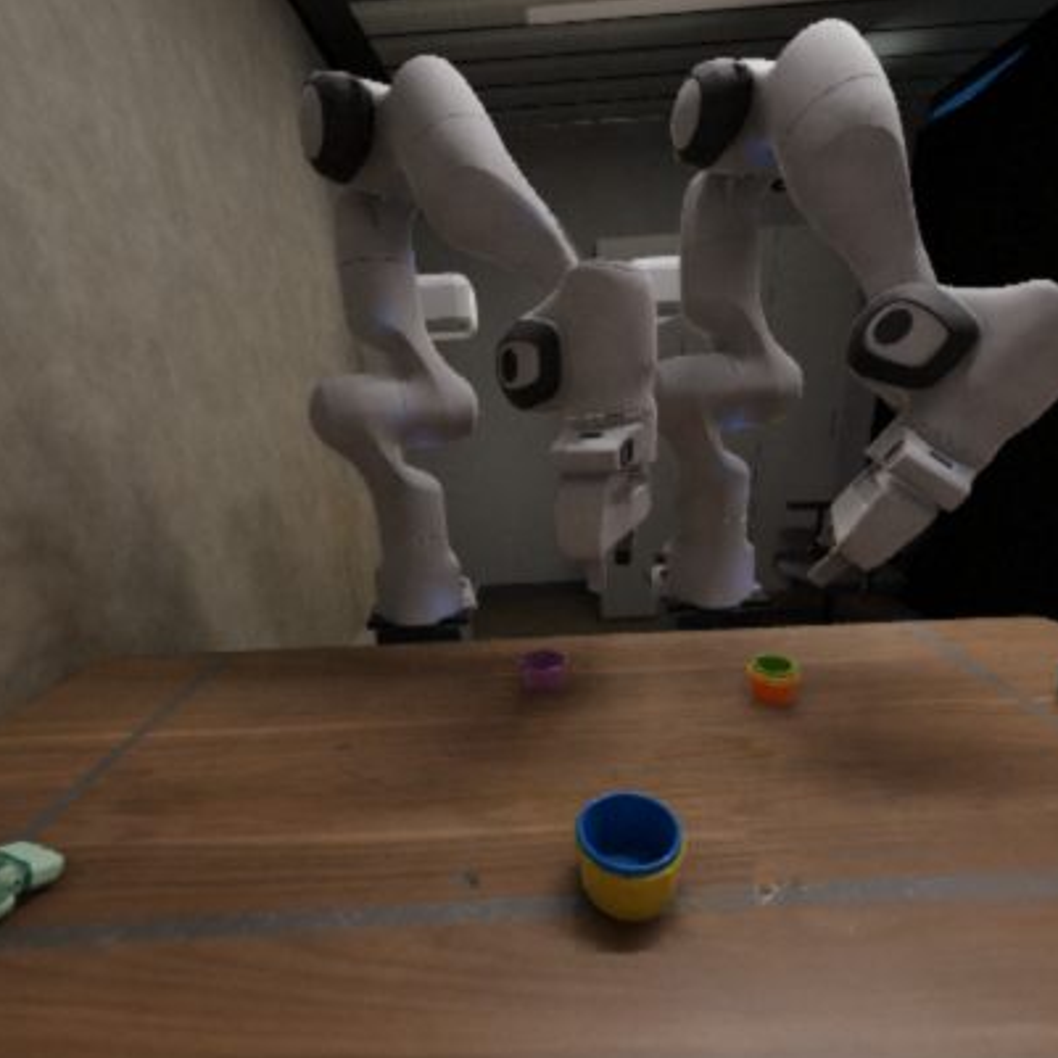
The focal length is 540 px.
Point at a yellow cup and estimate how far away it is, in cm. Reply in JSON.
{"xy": [658, 890], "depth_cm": 37.0}
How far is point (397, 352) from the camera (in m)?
0.782
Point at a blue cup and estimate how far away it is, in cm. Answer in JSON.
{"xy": [645, 824], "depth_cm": 42.6}
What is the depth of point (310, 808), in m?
0.503
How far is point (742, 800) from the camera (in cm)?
48.2
